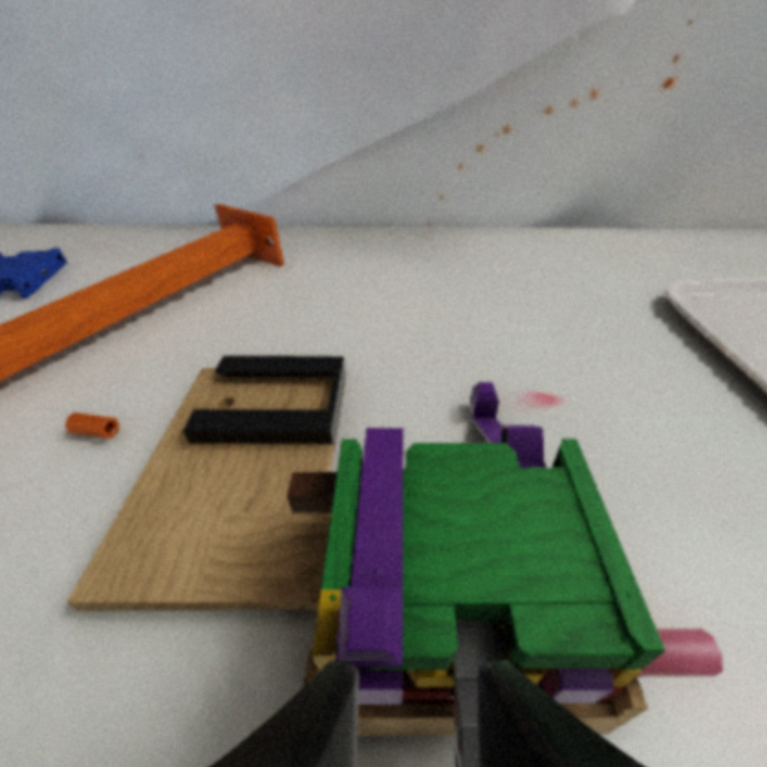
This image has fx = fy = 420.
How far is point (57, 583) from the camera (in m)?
0.174
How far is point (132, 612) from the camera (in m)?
0.166
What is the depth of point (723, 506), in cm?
20.6
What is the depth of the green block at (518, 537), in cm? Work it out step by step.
True span ≈ 5.8 cm
Endpoints: (518, 465), (518, 666)
Span in the image = 666 − 465 = 201 px
Depth = focal length × true span ÷ span in the image = 420 × 5.8 ÷ 201 = 12.1 cm
